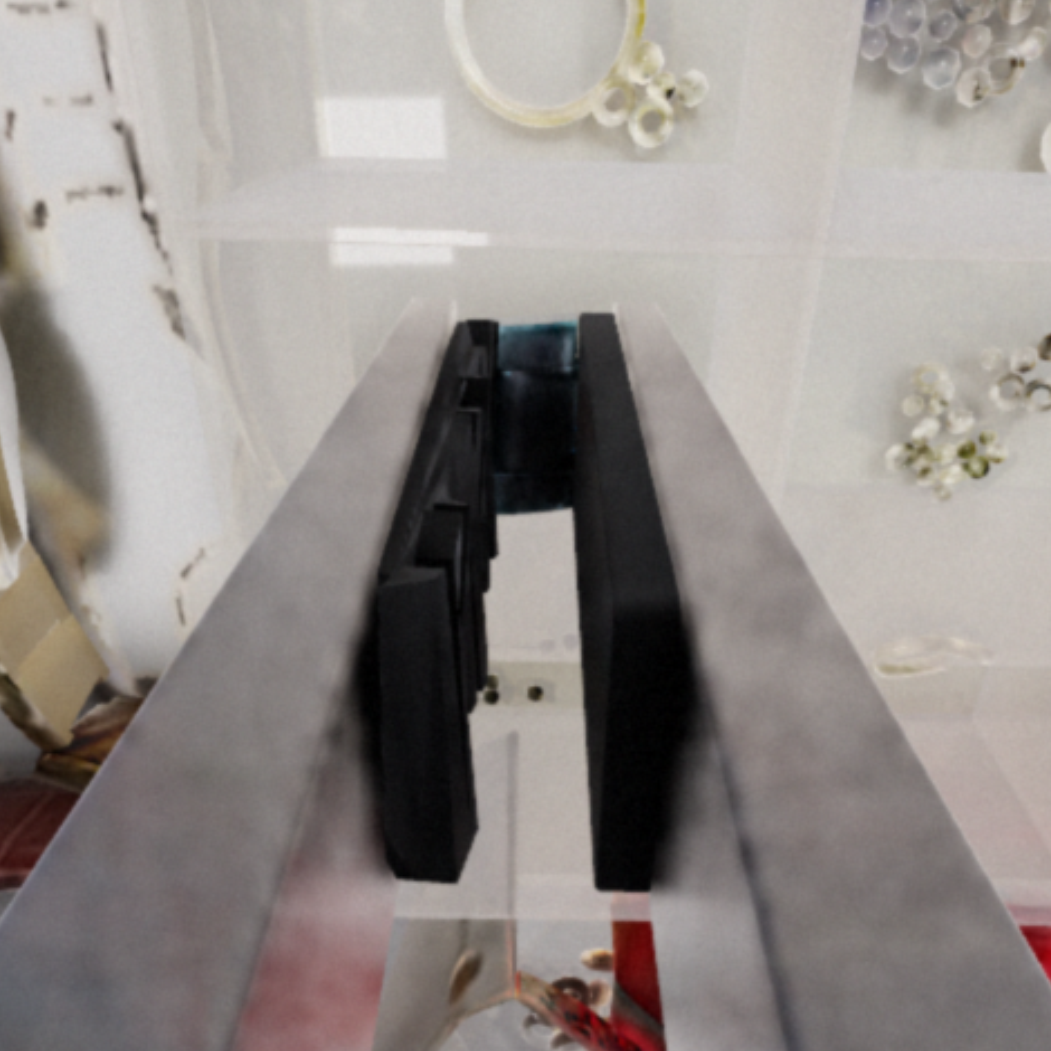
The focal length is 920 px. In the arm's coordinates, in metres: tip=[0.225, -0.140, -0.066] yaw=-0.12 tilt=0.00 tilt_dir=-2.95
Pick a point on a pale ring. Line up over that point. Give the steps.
Pale ring: at (647, 61)
Spot straight below the gripper: (536, 340)
Offset right in the image: about 0.011 m
Offset up in the image: about 0.027 m
Image right, in the arm's axes = (cos(yaw), sin(yaw)) = (cos(-0.12), sin(-0.12)) = (0.993, -0.120)
Image up, in the arm's axes = (-sin(yaw), cos(yaw)) = (0.120, 0.993)
Move = offset right * image right + offset up * image up = 0.011 * (0.993, -0.120) + 0.027 * (0.120, 0.993) = (0.014, 0.025) m
Target = tip + move = (0.225, -0.140) + (0.014, 0.025) = (0.239, -0.115) m
Distance to move = sqrt(0.014^2 + 0.025^2) = 0.029 m
Already lined up (within 0.02 m)? 0.029 >= 0.02, so no
